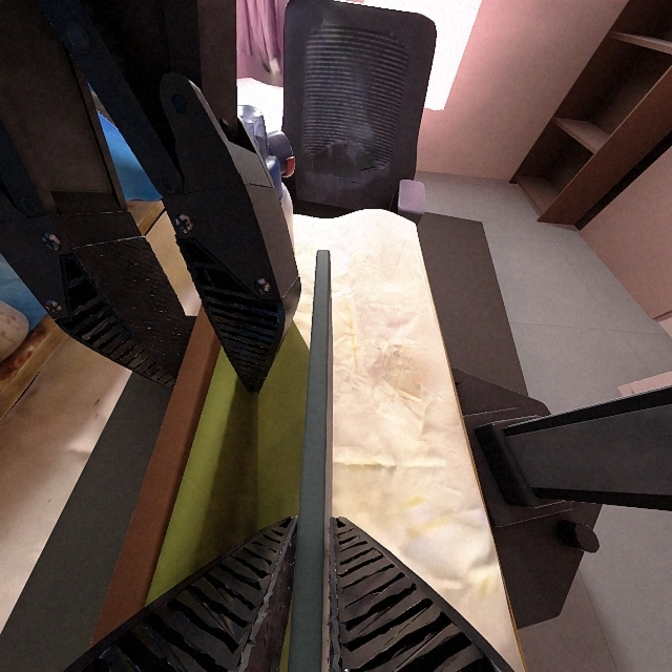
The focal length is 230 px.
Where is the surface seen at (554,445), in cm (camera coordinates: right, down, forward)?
(42.8, 21.4, 44.5)

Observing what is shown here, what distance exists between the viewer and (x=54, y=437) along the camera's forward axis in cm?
18.6

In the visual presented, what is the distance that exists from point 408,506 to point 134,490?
0.625 feet

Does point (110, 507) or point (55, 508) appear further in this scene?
point (55, 508)

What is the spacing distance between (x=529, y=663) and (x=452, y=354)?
95.6 centimetres

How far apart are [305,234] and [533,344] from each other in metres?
1.399

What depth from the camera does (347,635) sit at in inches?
1.48

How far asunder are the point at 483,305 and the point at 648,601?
118.6 centimetres

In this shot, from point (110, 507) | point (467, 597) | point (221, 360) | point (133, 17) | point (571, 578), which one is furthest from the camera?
point (571, 578)

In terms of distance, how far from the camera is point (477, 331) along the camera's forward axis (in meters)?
1.216

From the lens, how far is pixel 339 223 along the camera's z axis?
0.371m

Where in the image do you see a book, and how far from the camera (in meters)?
(171, 469), 0.077 meters

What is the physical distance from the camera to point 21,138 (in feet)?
0.181

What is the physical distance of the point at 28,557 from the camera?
0.156m

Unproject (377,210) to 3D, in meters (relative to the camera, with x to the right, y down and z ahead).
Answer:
(0.069, -0.207, 0.376)

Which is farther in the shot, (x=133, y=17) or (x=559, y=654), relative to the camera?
(x=559, y=654)

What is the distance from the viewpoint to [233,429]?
0.090 metres

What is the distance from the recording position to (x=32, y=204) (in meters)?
0.060
